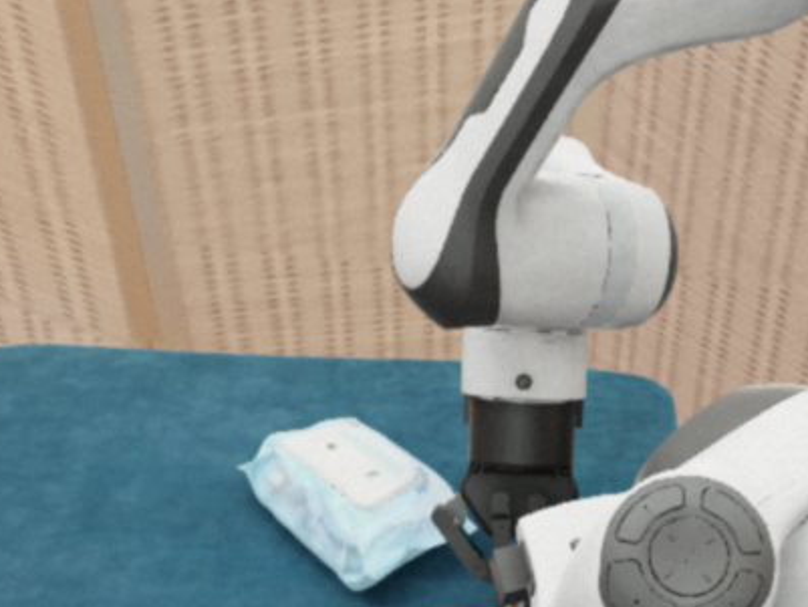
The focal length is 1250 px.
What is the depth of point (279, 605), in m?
0.99
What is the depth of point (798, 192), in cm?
146.2
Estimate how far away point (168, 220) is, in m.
1.57
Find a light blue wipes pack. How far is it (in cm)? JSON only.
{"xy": [373, 499], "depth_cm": 97.7}
